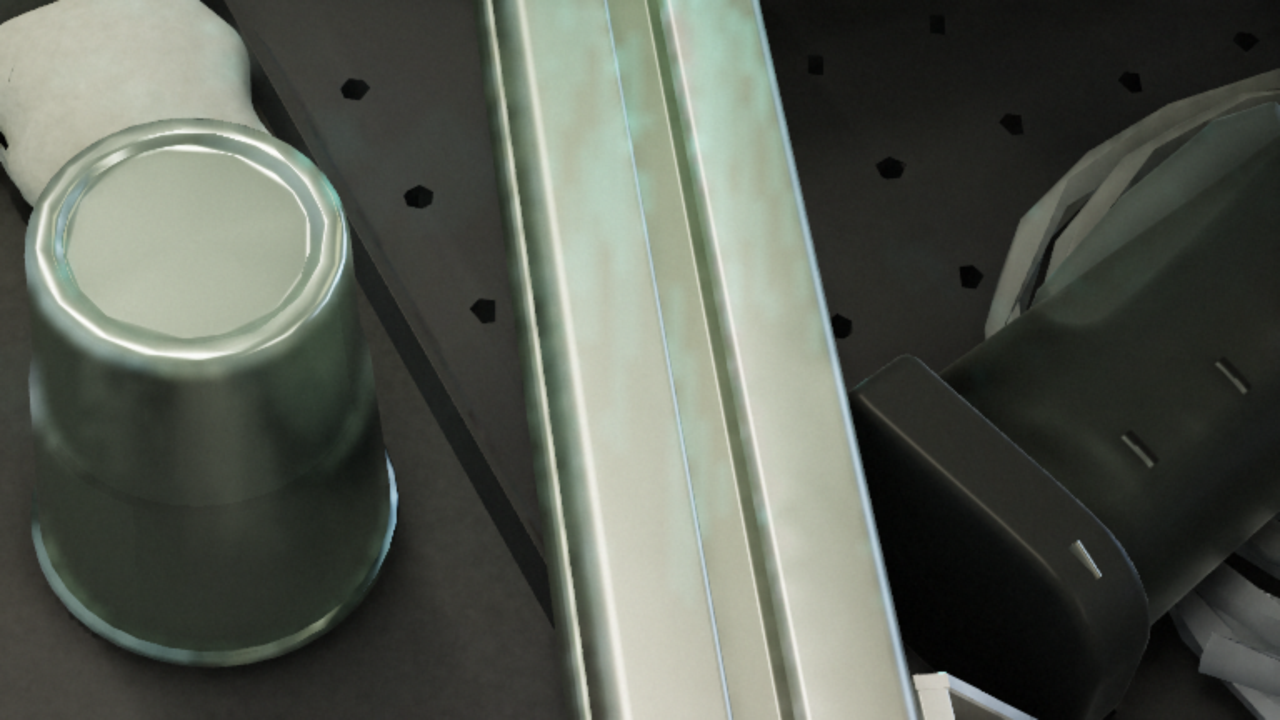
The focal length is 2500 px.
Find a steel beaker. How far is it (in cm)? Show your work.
Pixel: (284, 514)
Opposite edges: (206, 118), (217, 666)
Apparent size = √((217 − 206)² + (666 − 118)²) = 548 px
Physical size ≈ 8.2 cm
Distance = focal length × physical size ÷ apparent size = 2500 × 8.2 ÷ 548 = 37.4 cm
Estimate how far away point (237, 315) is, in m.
0.33
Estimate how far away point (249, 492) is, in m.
0.34
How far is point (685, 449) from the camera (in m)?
0.34
